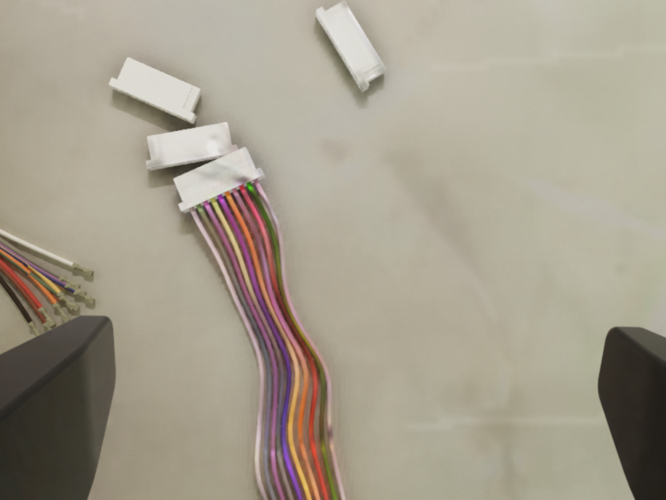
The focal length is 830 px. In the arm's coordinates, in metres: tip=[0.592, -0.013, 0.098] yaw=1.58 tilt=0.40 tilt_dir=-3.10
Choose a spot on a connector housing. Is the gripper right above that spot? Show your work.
Connector housing: at (182, 152)
Where the gripper would land: (330, 314)
Offset right in the picture ≈ -0.039 m
Offset up in the picture ≈ 0.041 m
Picture right, in the arm's axes = (cos(yaw), sin(yaw)) = (cos(1.58), sin(1.58)) = (-0.009, 1.000)
Picture up, in the arm's axes = (-sin(yaw), cos(yaw)) = (-1.000, -0.009)
Move = offset right × picture right + offset up × picture up = -0.039 × (-0.009, 1.000) + 0.041 × (-1.000, -0.009) = (-0.041, -0.039) m
Target = tip + move = (0.592, -0.013) + (-0.041, -0.039) = (0.551, -0.052) m
Length of the move = √((-0.041)² + (-0.039)²) = 0.057 m
Lined up (within 0.02 m)? 0.057 ≥ 0.02, so no
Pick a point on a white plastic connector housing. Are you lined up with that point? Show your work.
White plastic connector housing: at (171, 93)
Where the gripper would land: (330, 314)
Offset right in the picture ≈ -0.042 m
Offset up in the picture ≈ 0.056 m
Picture right, in the arm's axes = (cos(yaw), sin(yaw)) = (cos(1.58), sin(1.58)) = (-0.009, 1.000)
Picture up, in the arm's axes = (-sin(yaw), cos(yaw)) = (-1.000, -0.009)
Move = offset right × picture right + offset up × picture up = -0.042 × (-0.009, 1.000) + 0.056 × (-1.000, -0.009) = (-0.056, -0.043) m
Target = tip + move = (0.592, -0.013) + (-0.056, -0.043) = (0.536, -0.056) m
Length of the move = √((-0.056)² + (-0.043)²) = 0.071 m
Lined up (within 0.02 m)? 0.071 ≥ 0.02, so no
